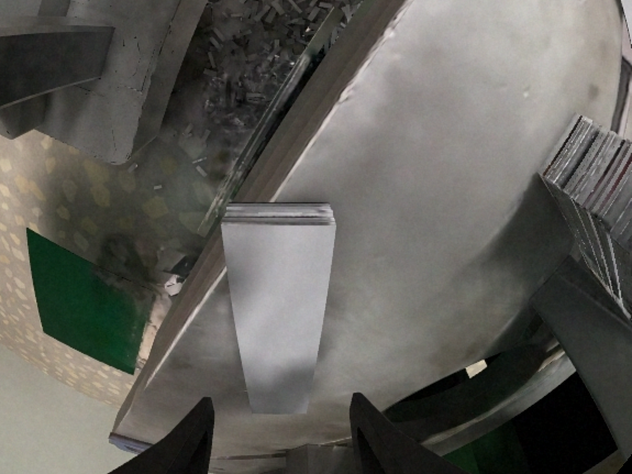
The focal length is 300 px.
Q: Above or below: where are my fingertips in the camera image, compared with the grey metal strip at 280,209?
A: below
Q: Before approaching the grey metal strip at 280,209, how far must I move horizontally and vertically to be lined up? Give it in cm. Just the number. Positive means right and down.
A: 0.0, -8.0
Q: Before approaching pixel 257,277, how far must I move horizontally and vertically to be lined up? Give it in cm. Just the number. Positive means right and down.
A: -0.9, -5.7
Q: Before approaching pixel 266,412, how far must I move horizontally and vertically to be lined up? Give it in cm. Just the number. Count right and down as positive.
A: -1.0, 6.6
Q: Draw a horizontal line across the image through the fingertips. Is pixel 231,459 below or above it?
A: below
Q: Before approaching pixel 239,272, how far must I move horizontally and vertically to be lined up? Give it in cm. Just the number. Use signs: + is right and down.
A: -1.5, -5.9
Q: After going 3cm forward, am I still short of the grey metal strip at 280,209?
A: no
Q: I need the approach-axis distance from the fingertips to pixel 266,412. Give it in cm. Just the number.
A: 4.5
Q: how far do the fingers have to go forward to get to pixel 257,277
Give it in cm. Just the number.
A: 1.2
